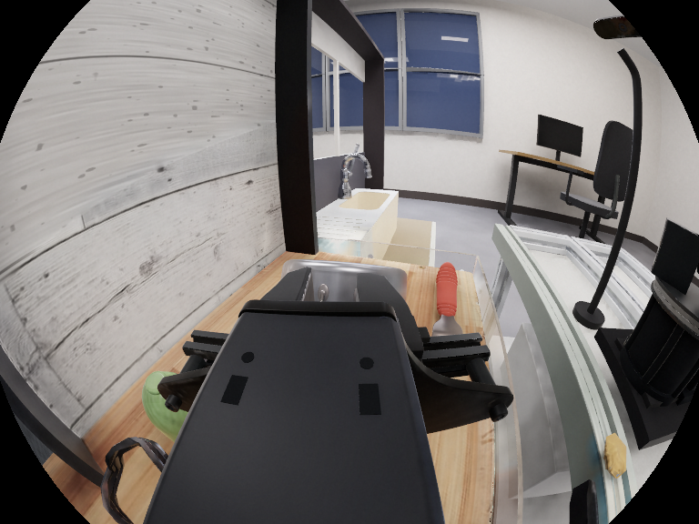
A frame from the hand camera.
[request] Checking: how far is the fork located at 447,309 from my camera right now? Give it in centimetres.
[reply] around 20.3 centimetres
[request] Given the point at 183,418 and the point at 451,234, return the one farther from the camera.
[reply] the point at 451,234
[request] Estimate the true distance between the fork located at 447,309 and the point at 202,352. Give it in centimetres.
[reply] around 18.8 centimetres
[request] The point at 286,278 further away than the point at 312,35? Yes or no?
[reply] no
